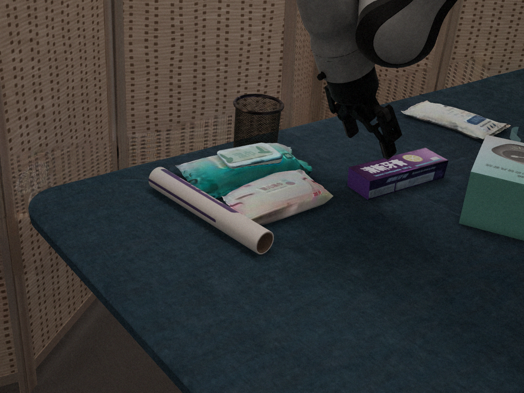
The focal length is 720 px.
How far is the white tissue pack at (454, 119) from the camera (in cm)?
152.0
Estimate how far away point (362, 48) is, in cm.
91.6
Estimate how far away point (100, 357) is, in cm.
188.2
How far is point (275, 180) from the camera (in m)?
1.16
